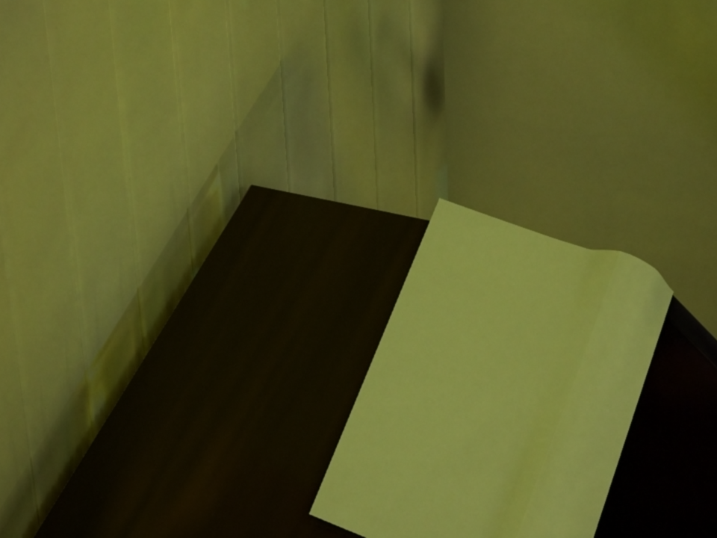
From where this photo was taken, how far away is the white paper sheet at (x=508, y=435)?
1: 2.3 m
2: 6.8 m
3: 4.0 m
1
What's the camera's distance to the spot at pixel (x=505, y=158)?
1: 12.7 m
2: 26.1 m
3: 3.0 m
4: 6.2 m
3
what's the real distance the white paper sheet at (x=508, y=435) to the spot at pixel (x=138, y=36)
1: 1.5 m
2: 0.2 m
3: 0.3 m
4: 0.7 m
3
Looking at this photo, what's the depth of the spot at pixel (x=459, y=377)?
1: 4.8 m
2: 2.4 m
2
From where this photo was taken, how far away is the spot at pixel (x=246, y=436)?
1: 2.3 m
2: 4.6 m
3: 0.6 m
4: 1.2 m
1
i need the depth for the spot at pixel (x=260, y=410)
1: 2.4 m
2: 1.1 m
1
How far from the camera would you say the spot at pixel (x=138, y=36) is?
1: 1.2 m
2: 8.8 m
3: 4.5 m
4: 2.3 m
4
